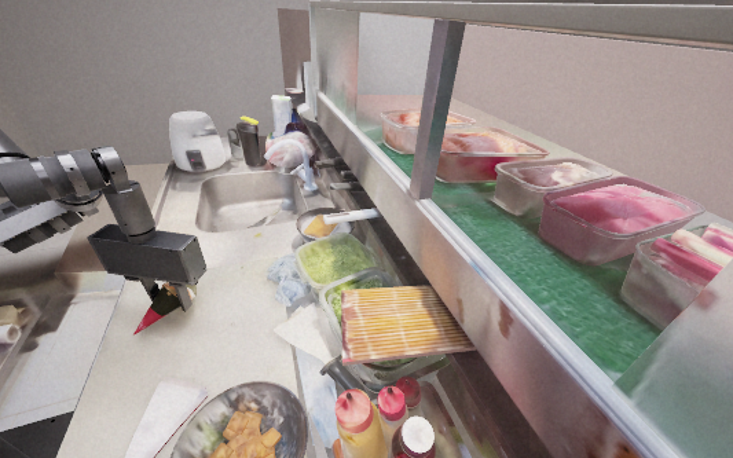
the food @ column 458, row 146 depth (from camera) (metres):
0.515
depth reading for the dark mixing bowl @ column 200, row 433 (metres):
0.460
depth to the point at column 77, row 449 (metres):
0.480
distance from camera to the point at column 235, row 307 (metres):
0.699
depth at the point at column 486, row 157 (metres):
0.512
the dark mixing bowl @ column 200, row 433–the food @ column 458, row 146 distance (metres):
0.598
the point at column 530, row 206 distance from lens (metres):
0.431
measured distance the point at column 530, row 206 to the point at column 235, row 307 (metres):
0.630
